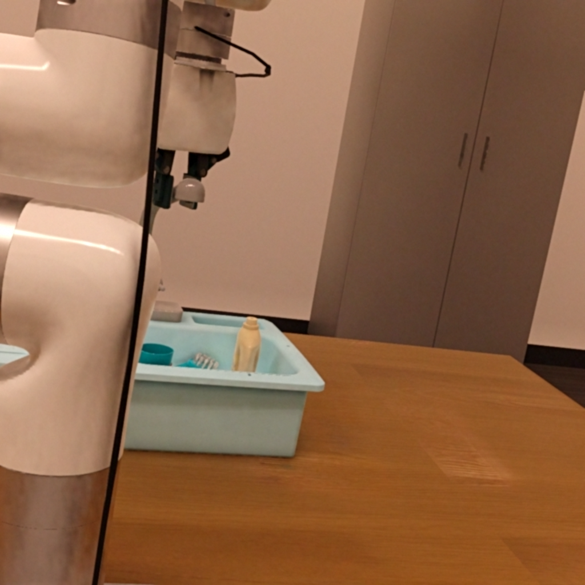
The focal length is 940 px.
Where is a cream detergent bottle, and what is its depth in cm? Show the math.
Location: (249, 330)
Endpoints: (236, 342), (260, 347)
Span in the image = √((260 − 236)² + (347 − 342)²) = 25 px
Actual span ≈ 2.9 cm
Distance = focal length × actual span / span in the image = 940 × 2.9 / 25 = 109.0 cm
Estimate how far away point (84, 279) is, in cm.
56.8
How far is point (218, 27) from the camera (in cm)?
106.1
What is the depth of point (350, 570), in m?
0.865
